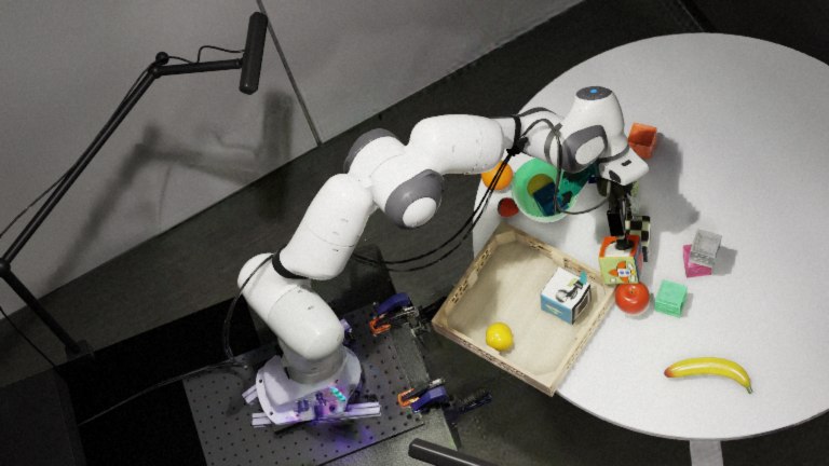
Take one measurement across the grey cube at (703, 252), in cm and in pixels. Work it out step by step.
Physical size ≈ 7.6 cm
Edges: (700, 265), (709, 232)
Size in the image = √((709 - 700)² + (265 - 232)²) = 34 px
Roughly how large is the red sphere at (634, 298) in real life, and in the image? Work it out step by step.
Physical size ≈ 7.2 cm
Edges: (615, 298), (649, 298)
Size in the image = 649 - 615 = 34 px
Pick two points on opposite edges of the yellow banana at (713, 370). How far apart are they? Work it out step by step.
Physical size ≈ 15.6 cm
Edges: (674, 363), (750, 378)
Size in the image = √((750 - 674)² + (378 - 363)²) = 77 px
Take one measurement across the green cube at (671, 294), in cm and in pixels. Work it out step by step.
Physical size ≈ 7.1 cm
Edges: (666, 313), (675, 282)
Size in the image = √((675 - 666)² + (313 - 282)²) = 32 px
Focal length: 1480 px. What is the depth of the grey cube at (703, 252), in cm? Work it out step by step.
Depth = focal length · physical size / size in the image = 1480 · 7.6 / 34 = 330.8 cm
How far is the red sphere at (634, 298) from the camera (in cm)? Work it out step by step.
Depth = focal length · physical size / size in the image = 1480 · 7.2 / 34 = 313.4 cm
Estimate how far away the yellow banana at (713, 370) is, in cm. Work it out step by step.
Depth = focal length · physical size / size in the image = 1480 · 15.6 / 77 = 299.8 cm
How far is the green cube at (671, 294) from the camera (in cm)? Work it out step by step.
Depth = focal length · physical size / size in the image = 1480 · 7.1 / 32 = 328.4 cm
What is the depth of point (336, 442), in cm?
307.0
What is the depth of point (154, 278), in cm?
425.1
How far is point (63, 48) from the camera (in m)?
3.521
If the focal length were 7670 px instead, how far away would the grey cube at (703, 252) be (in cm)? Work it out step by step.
Depth = focal length · physical size / size in the image = 7670 · 7.6 / 34 = 1714.5 cm
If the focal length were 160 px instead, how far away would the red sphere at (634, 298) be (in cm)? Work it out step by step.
Depth = focal length · physical size / size in the image = 160 · 7.2 / 34 = 33.9 cm
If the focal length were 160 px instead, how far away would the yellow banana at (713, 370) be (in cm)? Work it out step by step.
Depth = focal length · physical size / size in the image = 160 · 15.6 / 77 = 32.4 cm
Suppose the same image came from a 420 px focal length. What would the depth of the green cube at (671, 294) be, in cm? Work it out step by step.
Depth = focal length · physical size / size in the image = 420 · 7.1 / 32 = 93.2 cm
